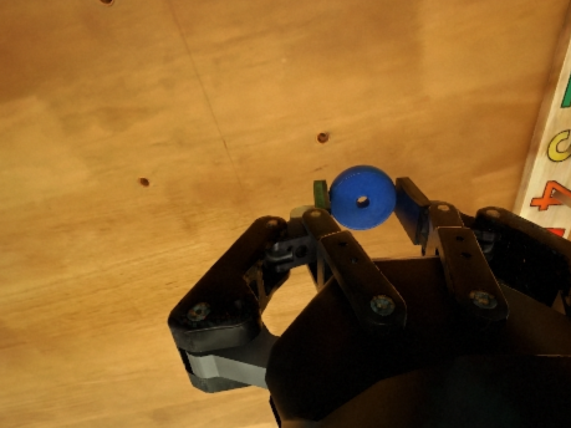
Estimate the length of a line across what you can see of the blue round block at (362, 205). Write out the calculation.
Real size ≈ 3.8 cm
Endpoints: (362, 164), (362, 229)
Size in pixels = 229 - 164 = 65 px
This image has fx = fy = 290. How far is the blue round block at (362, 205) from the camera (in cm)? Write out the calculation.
Distance = focal length × real size / size in pixels = 290 × 3.8 / 65 = 17.0 cm
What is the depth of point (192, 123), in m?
0.23
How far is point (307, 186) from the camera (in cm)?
26.1
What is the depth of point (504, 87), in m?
0.23
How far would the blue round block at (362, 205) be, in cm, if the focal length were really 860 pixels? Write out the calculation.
Distance = focal length × real size / size in pixels = 860 × 3.8 / 65 = 50.3 cm
